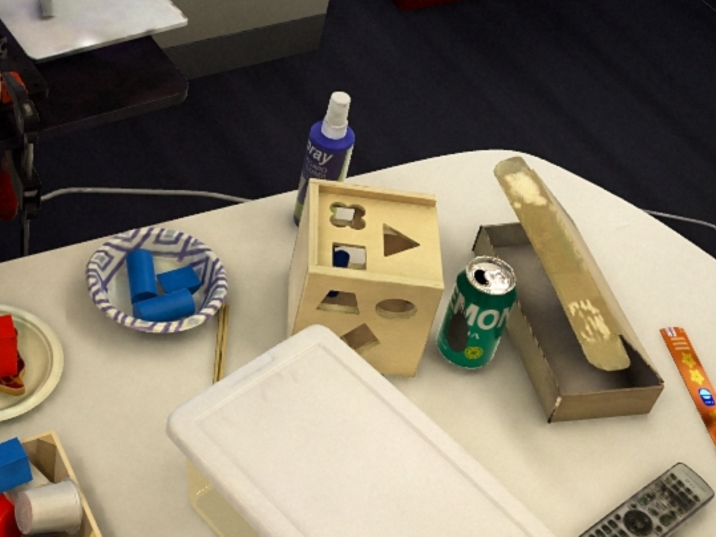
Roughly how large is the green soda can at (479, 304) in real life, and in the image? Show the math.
Real size ≈ 12.6 cm
Edges: (457, 365), (497, 259)
Apparent size = sqrt((497 - 457)^2 + (365 - 259)^2) = 113 px
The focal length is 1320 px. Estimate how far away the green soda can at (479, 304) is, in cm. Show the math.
Depth = focal length * real size / apparent size = 1320 * 12.6 / 113 = 147.2 cm
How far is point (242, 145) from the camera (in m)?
2.811
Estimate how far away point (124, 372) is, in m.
1.361
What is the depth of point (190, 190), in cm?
267.9
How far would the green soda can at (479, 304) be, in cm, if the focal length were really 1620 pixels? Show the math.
Depth = focal length * real size / apparent size = 1620 * 12.6 / 113 = 180.6 cm
